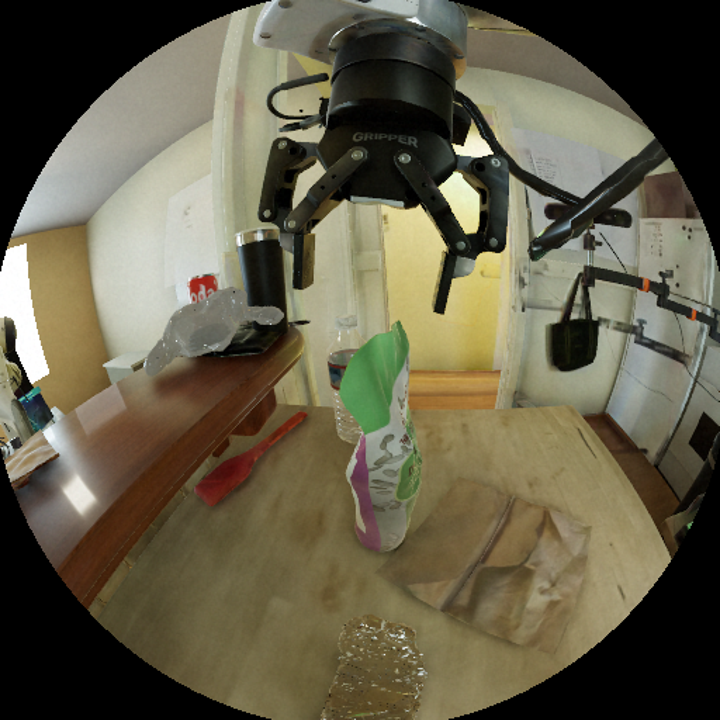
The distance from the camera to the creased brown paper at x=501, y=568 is 163 millimeters.
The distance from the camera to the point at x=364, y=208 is 1327 millimeters.
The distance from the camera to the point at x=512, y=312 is 1421 millimeters.
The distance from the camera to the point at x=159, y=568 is 156 millimeters.
